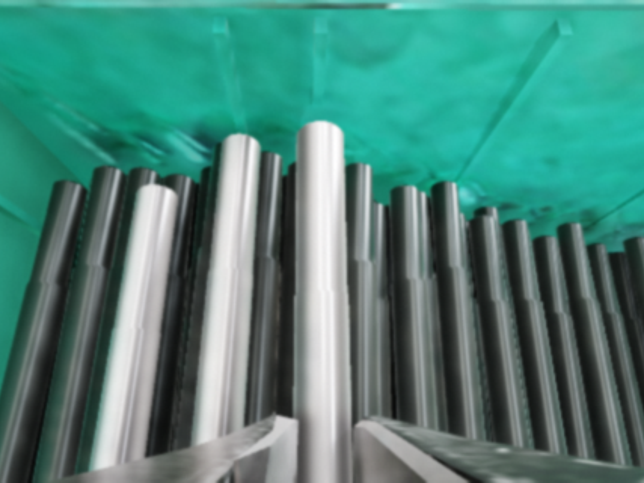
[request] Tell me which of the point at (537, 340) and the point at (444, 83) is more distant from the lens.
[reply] point at (537, 340)
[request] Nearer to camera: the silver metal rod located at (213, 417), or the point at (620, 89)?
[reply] silver metal rod located at (213, 417)
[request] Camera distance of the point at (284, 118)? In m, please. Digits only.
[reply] 0.127
